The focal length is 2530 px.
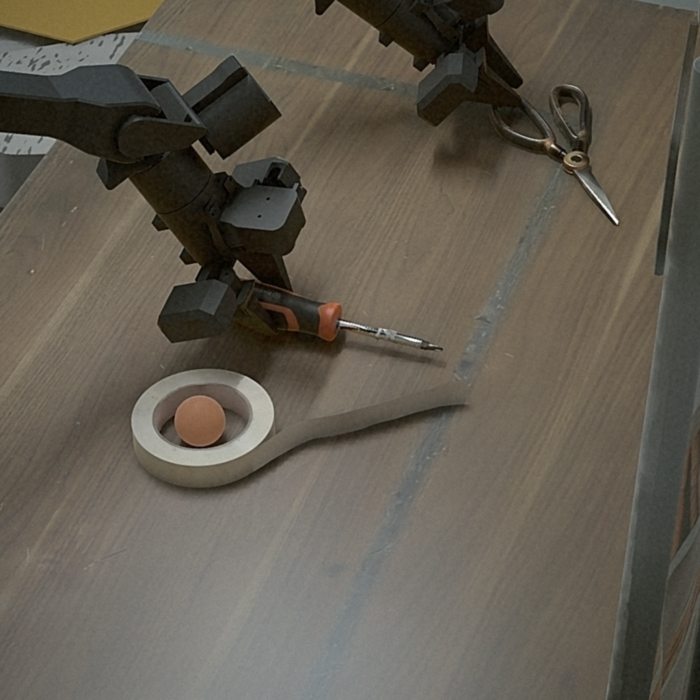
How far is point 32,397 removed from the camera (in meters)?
2.102

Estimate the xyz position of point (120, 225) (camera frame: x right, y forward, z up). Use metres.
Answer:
(-0.206, 2.272, 0.111)

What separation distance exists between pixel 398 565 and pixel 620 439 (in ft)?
0.742

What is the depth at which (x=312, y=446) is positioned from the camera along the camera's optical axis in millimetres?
2048

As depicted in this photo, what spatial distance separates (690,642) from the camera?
5.364ft

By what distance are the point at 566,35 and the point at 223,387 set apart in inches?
24.34

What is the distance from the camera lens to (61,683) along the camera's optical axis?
73.34 inches

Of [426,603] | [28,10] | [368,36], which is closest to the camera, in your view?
[426,603]

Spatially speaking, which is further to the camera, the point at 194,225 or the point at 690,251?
the point at 194,225

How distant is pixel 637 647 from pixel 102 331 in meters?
1.132

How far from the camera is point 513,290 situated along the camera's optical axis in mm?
2188

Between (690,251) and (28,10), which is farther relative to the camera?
(28,10)

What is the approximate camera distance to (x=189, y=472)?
2004mm

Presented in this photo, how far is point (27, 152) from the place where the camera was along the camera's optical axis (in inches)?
135.17

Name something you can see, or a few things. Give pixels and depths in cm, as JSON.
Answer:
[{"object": "scissors", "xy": [580, 158], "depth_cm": 231.0}, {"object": "orange ball", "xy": [195, 415], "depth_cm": 202.4}, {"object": "screwdriver", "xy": [323, 316], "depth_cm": 212.3}, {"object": "masking tape", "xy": [146, 443], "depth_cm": 202.0}]

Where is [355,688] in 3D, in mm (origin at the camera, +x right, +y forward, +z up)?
(4, 1851, -248)

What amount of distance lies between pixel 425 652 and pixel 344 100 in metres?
0.707

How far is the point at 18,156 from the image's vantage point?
364.2 centimetres
